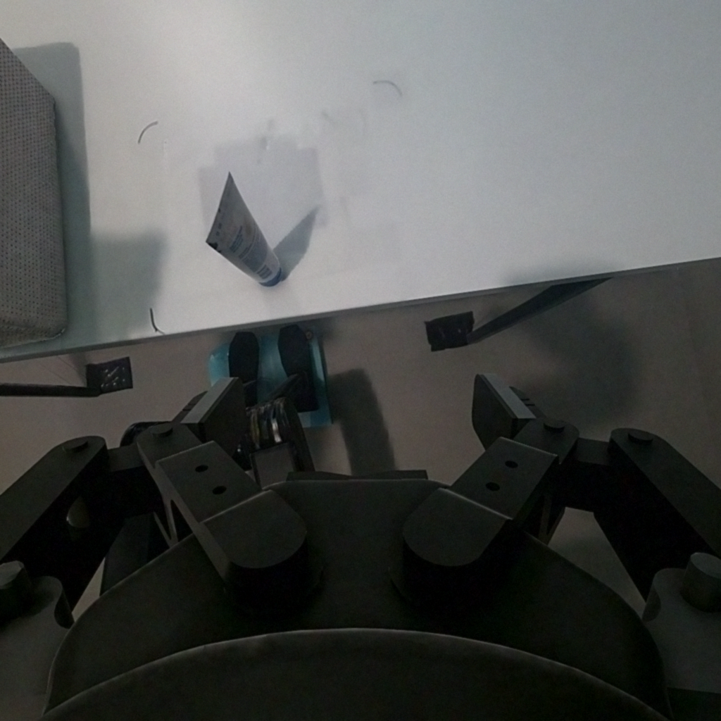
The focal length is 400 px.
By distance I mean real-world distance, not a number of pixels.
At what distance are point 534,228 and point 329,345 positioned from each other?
0.823 metres

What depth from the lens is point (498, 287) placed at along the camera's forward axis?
452 millimetres

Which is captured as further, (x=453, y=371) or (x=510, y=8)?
(x=453, y=371)

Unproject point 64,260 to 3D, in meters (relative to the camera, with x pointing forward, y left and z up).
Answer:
(0.474, 0.354, 0.120)

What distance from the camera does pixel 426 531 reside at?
2.31 inches

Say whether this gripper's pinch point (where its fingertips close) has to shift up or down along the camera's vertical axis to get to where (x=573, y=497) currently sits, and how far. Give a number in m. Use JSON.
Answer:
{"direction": "down", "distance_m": 0.022}

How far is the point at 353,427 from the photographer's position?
1.189 m

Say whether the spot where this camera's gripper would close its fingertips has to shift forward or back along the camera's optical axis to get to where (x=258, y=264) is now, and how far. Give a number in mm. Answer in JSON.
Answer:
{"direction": "forward", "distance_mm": 238}

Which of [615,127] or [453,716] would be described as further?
[615,127]

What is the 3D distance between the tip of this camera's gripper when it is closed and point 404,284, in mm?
322

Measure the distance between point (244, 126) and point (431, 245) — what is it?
273 mm

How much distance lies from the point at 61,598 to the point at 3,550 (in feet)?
0.041

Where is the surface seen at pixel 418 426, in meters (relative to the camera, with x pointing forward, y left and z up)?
(1.182, -0.173, -0.196)

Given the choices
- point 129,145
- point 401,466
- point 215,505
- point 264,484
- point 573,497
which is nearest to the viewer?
point 215,505

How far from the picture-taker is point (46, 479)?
0.085m

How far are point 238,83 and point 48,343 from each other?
38.9 centimetres

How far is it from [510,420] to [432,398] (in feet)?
3.600

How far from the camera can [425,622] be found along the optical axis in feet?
0.179

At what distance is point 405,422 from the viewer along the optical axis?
1185 millimetres

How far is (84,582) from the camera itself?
0.284 ft

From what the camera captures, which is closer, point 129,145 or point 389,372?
point 129,145

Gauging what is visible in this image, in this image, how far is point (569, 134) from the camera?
0.469 m

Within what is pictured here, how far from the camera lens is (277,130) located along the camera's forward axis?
19.01 inches

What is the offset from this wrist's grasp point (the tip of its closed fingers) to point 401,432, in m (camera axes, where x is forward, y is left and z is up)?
(1.028, -0.123, -0.203)

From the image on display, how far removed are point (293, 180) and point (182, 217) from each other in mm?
140

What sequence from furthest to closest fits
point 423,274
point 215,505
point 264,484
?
point 264,484 > point 423,274 > point 215,505

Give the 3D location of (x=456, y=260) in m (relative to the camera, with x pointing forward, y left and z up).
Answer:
(0.457, -0.111, 0.115)
